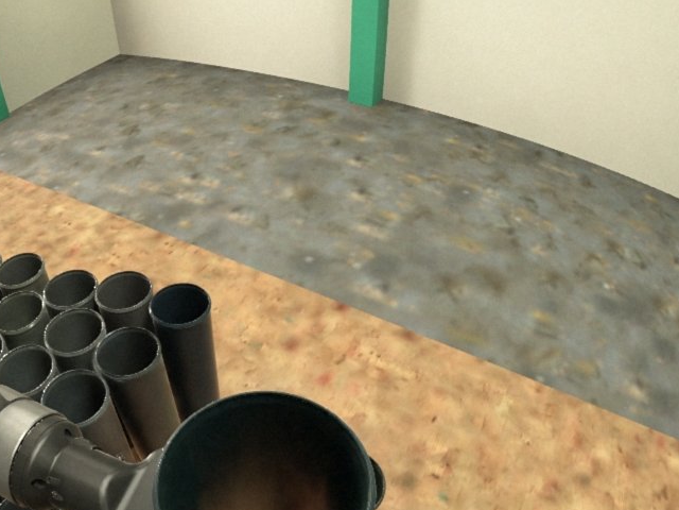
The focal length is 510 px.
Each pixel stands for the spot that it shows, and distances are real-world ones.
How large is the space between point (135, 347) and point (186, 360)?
0.077m

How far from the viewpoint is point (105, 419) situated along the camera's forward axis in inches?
20.92

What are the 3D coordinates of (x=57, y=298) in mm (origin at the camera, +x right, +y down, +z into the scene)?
(-442, 64, 709)

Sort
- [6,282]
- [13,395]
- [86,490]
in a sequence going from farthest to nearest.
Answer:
1. [6,282]
2. [13,395]
3. [86,490]

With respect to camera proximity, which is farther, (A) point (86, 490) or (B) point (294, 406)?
(A) point (86, 490)

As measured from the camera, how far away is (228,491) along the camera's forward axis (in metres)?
0.271

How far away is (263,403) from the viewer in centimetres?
21.4

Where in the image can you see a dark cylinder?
(263, 475)

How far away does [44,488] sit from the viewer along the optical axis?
255mm

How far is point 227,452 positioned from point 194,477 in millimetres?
22

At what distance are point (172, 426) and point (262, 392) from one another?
1.826ft

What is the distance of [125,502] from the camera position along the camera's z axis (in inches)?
10.39

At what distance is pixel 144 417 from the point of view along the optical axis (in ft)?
2.058

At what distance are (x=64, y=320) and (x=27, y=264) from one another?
0.189 metres

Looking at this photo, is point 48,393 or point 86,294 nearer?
point 48,393

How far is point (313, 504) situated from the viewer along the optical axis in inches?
11.04

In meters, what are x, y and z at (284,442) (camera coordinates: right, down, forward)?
(-0.026, 0.094, 0.240)

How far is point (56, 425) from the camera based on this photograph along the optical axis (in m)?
0.278
